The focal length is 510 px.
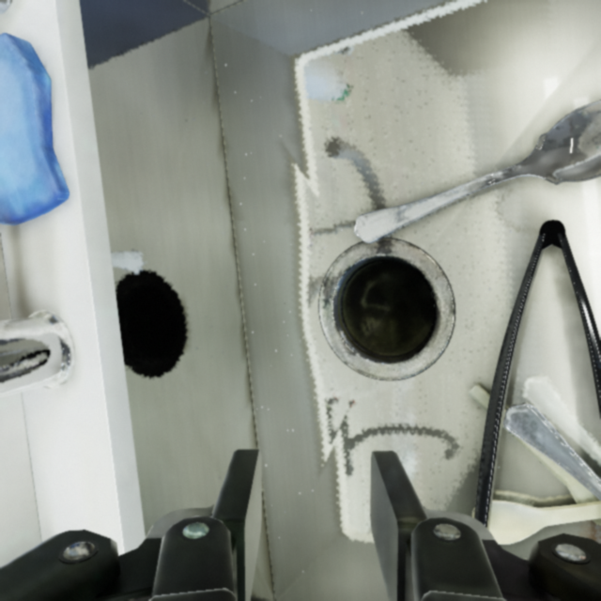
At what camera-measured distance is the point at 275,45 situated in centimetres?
44.2

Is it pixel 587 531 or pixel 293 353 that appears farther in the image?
pixel 293 353

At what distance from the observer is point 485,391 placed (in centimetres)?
38.7

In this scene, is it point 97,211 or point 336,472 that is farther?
point 336,472

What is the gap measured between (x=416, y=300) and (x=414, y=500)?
33.2 cm

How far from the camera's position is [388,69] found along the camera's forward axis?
0.40 metres

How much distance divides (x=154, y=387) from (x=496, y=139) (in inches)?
12.14

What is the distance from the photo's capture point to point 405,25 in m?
0.39

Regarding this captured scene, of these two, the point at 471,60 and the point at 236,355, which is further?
the point at 236,355

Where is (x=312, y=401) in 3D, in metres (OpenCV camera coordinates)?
(0.011, 0.091, 0.461)

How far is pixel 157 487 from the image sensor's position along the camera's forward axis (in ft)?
1.24

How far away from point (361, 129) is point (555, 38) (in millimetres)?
146

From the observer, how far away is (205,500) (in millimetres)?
422

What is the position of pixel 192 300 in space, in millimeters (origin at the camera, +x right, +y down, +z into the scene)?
(-90, 0, 425)

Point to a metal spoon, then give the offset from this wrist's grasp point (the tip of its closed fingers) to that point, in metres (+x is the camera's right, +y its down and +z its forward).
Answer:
[576, 151], offset (0.180, -0.148, 0.205)

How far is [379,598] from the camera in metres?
0.44

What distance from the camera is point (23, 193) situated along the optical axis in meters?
0.34

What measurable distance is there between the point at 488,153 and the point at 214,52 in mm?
269
